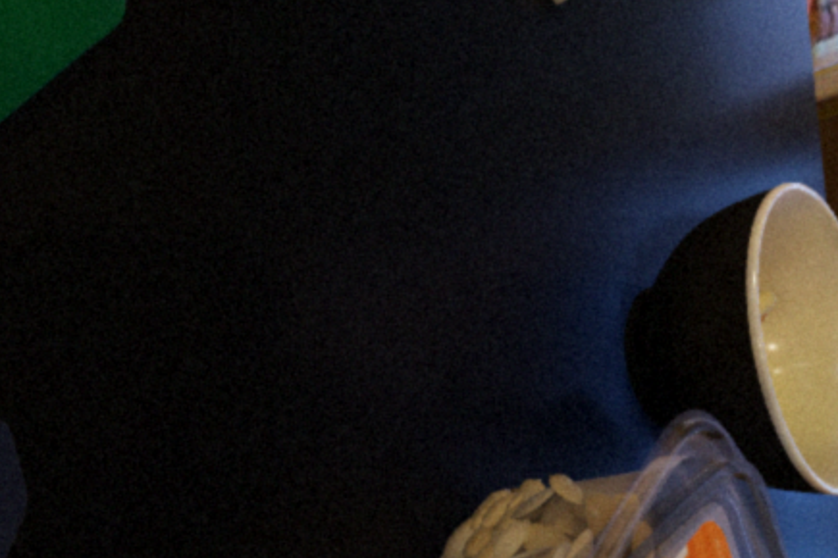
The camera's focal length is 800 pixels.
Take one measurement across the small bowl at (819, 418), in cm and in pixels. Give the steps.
Physical size ≈ 9.7 cm
Edge pixels: (717, 212), (786, 490)
Size in pixels = √((786 − 717)² + (490 − 212)²) = 286 px
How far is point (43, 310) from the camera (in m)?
0.159
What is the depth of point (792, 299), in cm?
33.4
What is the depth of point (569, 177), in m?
0.299
